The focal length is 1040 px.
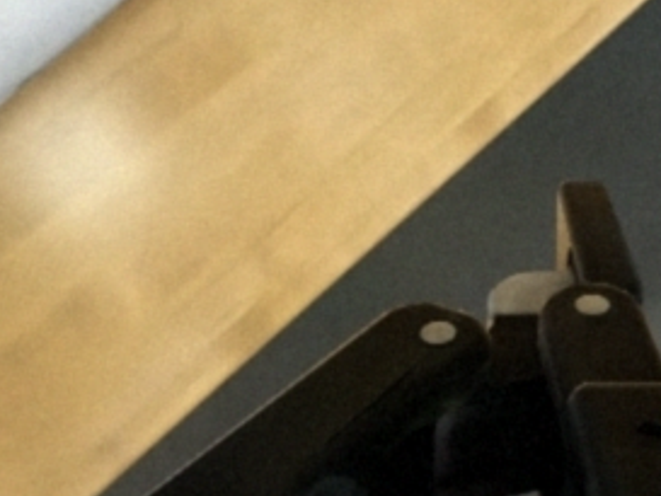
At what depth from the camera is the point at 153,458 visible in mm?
1704

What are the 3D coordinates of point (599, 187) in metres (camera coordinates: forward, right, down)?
(0.156, 0.041, -0.009)

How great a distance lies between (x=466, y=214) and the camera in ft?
6.18

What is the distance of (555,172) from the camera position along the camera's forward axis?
1.98 meters

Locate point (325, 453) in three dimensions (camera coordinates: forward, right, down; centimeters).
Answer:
(9.9, 0.0, 1.9)

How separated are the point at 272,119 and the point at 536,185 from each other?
1655 mm

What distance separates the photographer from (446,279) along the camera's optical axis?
1.92 meters

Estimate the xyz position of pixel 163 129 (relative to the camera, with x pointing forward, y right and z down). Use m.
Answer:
(0.340, -0.053, -0.038)

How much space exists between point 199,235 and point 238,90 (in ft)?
0.17

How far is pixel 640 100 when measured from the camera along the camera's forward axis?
2041 mm

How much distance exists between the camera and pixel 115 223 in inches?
13.53

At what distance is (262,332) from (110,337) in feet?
0.20

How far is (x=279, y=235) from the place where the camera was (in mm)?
382

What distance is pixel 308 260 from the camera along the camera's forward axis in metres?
0.39

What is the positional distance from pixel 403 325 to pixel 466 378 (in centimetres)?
1.0

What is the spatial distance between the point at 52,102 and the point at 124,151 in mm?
29

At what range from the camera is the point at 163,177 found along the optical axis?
1.138 feet
